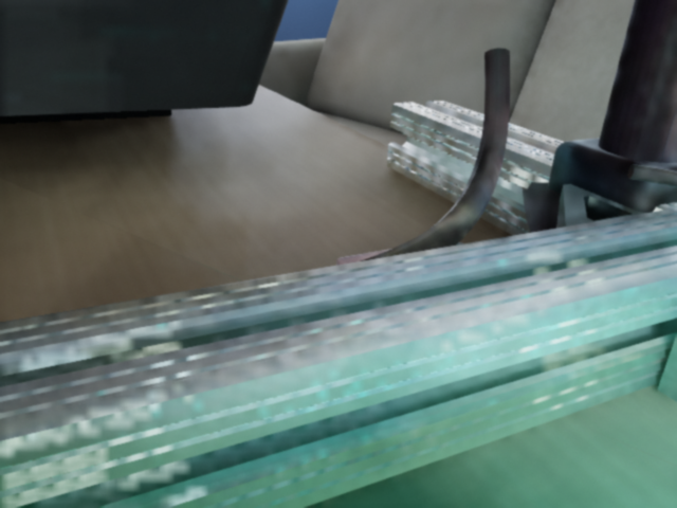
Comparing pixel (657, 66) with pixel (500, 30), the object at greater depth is pixel (500, 30).
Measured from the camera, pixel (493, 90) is 235 millimetres away.
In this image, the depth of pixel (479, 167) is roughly 221 millimetres.
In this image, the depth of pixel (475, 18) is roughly 1330 millimetres.
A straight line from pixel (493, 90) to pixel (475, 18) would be 1211 millimetres long.
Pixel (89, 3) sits 249 millimetres from the camera.
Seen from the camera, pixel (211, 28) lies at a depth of 277 millimetres.
